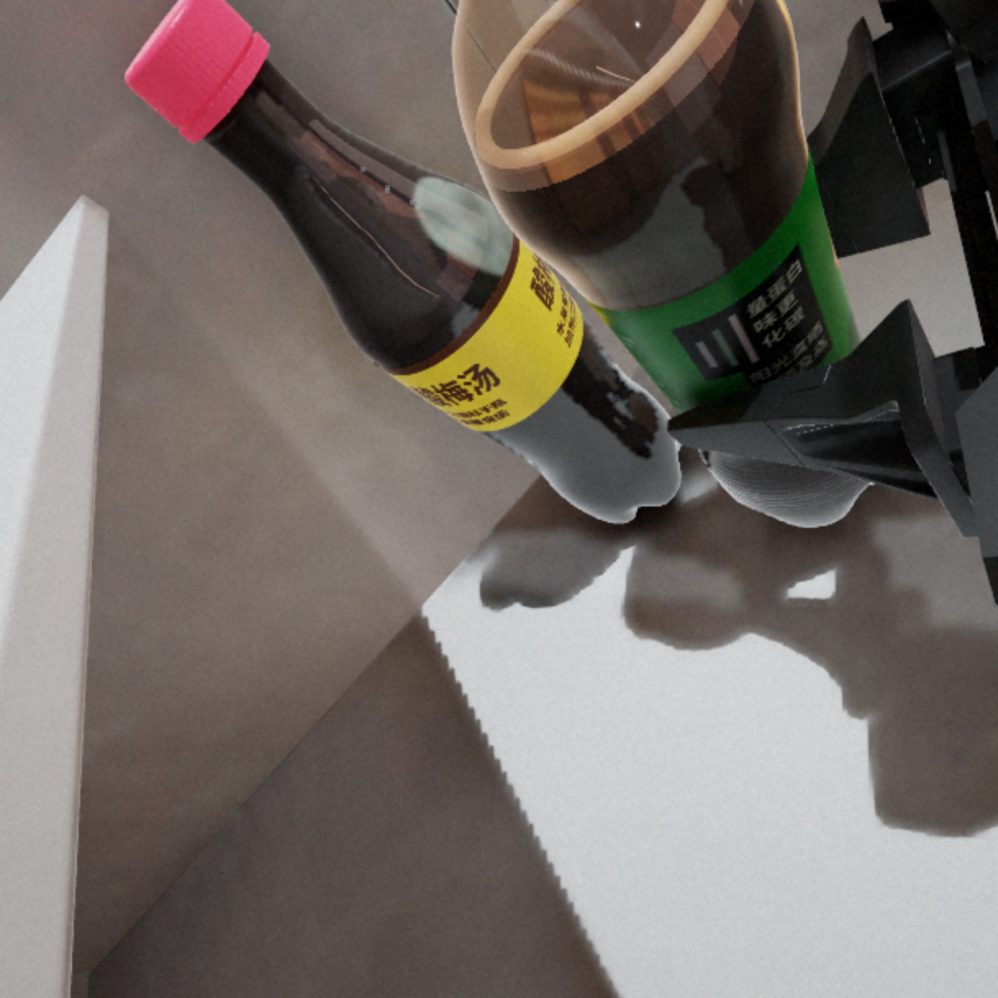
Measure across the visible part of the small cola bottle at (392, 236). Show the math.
Real size ≈ 20.0 cm
Edges: (254, 77), (634, 516)
Size in pixels = √((634 - 254)² + (516 - 77)²) = 581 px
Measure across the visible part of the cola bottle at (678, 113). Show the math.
Real size ≈ 6.1 cm
Edges: (475, 158), (799, 87)
Size in pixels = √((799 - 475)² + (158 - 87)²) = 332 px
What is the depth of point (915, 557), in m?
0.224
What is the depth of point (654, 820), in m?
0.237
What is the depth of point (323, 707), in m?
0.370
